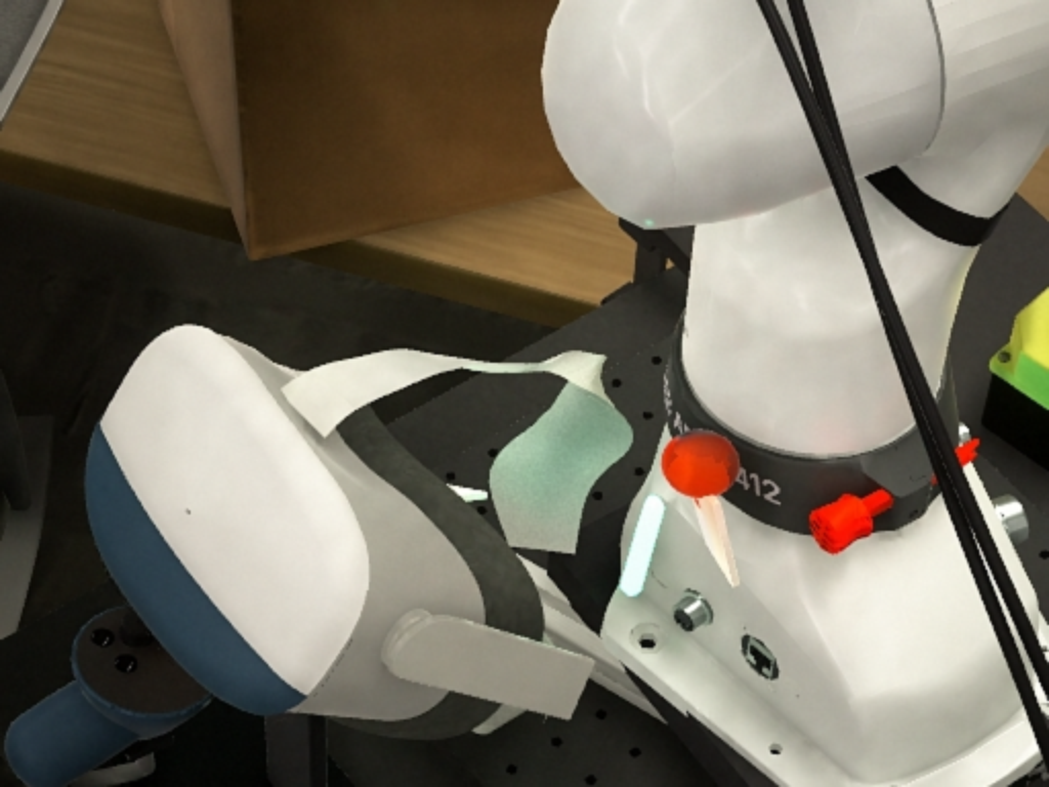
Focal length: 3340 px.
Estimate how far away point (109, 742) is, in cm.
143.1
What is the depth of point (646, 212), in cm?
121.2
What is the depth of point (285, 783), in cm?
146.8
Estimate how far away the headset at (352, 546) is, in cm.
136.3
